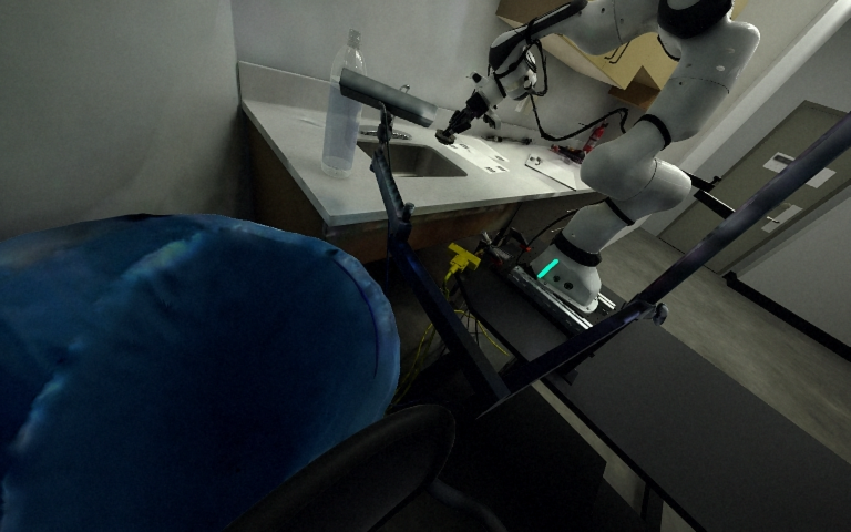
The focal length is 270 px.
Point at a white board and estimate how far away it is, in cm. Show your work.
Location: (559, 172)
Opposite edges: (527, 158), (574, 182)
Apparent size = sqrt((574 - 527)^2 + (182 - 158)^2) = 53 px
Real size: about 30.3 cm
Depth = focal length * real size / apparent size = 270 * 30.3 / 53 = 154.4 cm
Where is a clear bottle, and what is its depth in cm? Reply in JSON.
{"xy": [335, 160], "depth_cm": 63.0}
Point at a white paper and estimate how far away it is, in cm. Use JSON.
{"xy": [481, 161], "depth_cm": 122.3}
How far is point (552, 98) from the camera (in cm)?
183.9
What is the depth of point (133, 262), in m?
0.433
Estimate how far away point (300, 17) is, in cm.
78.8
